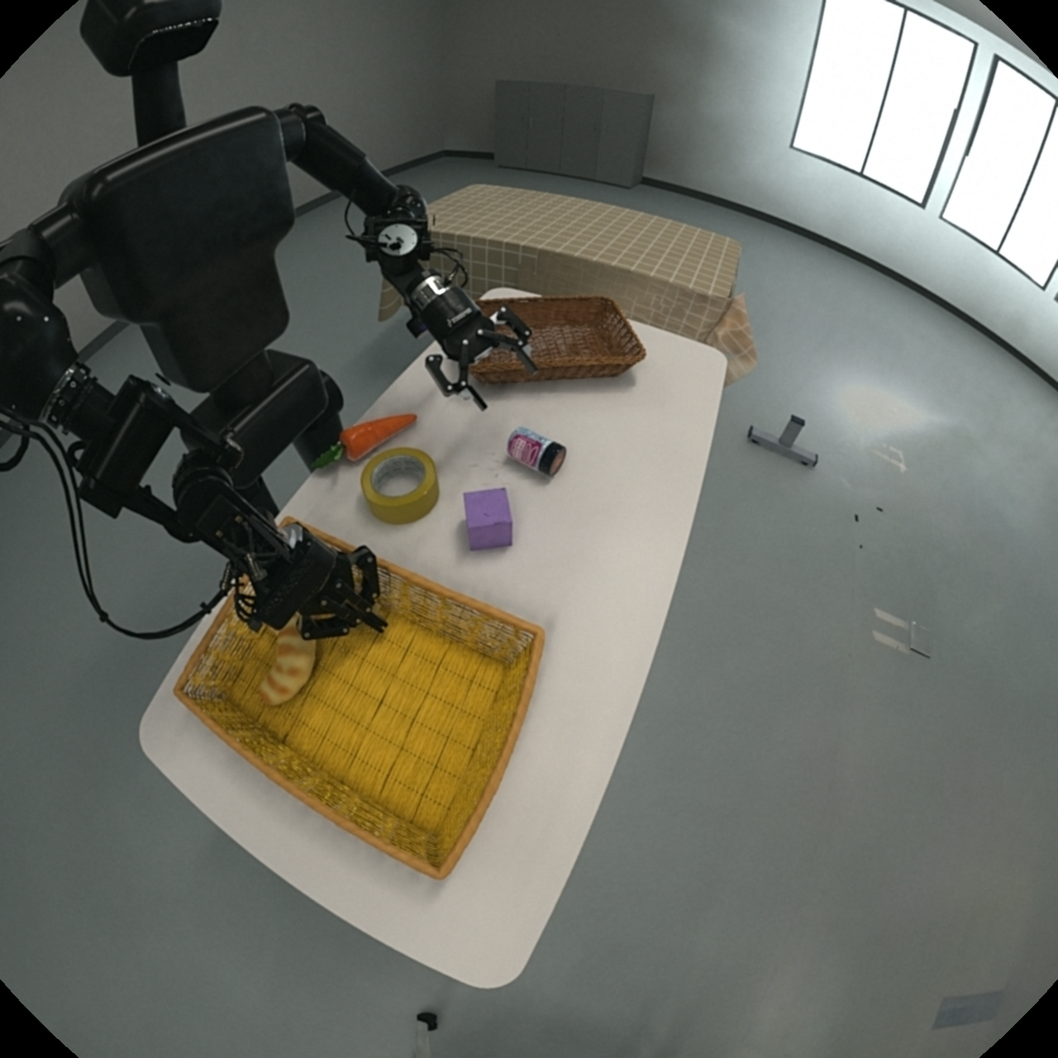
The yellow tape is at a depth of 66 cm.
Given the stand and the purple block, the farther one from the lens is the stand.
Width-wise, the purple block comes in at 6 cm.
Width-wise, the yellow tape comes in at 11 cm.
